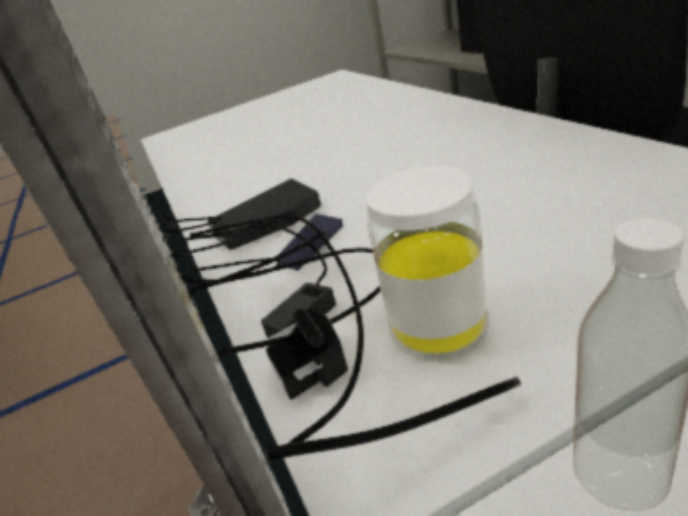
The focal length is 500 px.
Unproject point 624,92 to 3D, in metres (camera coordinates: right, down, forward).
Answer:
(0.493, -0.292, 0.905)

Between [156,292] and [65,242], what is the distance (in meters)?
0.038

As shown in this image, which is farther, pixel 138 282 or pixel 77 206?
pixel 138 282

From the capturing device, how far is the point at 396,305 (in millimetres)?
487

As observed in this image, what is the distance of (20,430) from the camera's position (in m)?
0.430

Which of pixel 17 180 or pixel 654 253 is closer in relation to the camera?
pixel 654 253

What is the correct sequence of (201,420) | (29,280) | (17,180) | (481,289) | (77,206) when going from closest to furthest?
(77,206) → (201,420) → (481,289) → (29,280) → (17,180)

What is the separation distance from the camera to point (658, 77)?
835mm

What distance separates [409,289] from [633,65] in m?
0.680

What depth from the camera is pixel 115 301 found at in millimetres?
189

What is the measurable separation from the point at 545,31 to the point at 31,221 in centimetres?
102.6

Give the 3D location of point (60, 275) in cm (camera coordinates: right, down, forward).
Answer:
(-39.0, 2.4, 67.5)

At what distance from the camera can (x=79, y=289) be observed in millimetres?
627

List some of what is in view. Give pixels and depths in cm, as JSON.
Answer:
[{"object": "black blocky gadget", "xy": [325, 343], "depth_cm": 50.0}, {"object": "clear bottle", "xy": [638, 423], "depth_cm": 30.4}, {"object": "jar", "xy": [418, 283], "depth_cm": 45.6}]

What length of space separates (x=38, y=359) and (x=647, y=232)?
1.817 ft

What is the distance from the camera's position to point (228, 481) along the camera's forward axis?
0.861ft

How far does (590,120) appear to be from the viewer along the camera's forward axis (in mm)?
1009

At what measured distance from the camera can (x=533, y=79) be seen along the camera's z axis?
3.556ft
